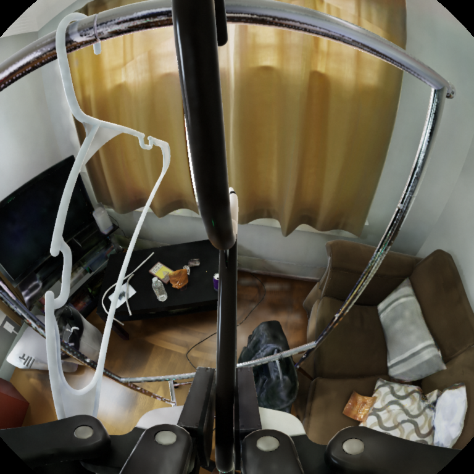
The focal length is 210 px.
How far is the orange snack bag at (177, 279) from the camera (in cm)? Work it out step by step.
True size ≈ 11.7 cm
Endpoints: (169, 281), (187, 277)
Apparent size = √((187 - 169)² + (281 - 277)²) = 18 px
Distance from the camera = focal length · true size / apparent size = 210 · 11.7 / 18 = 136.5 cm
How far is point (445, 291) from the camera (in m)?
0.775
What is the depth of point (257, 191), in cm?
126.0
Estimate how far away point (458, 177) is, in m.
0.908
